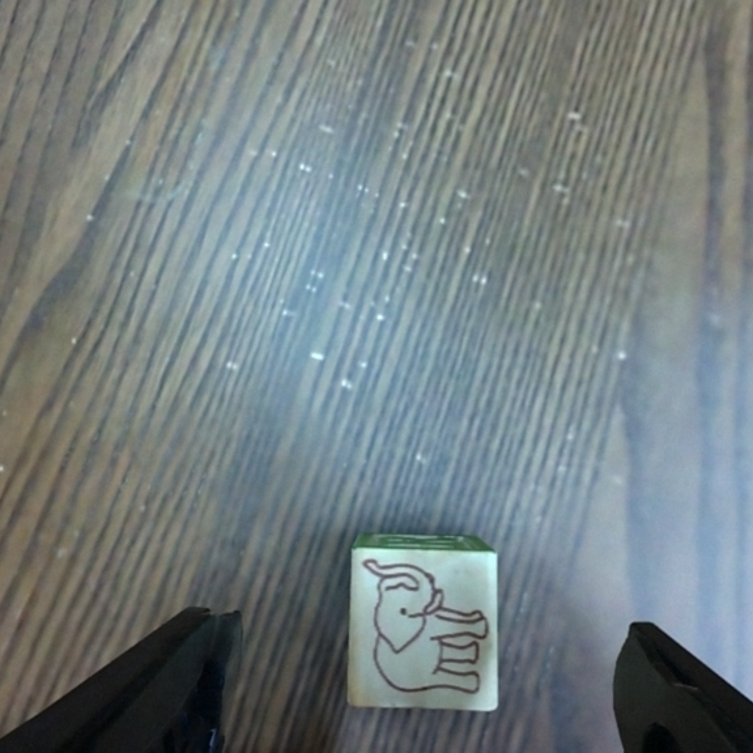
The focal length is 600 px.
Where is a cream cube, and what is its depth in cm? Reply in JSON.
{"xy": [404, 646], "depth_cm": 11.9}
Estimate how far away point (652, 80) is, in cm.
17.0
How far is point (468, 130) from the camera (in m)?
0.168
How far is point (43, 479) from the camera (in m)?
0.155
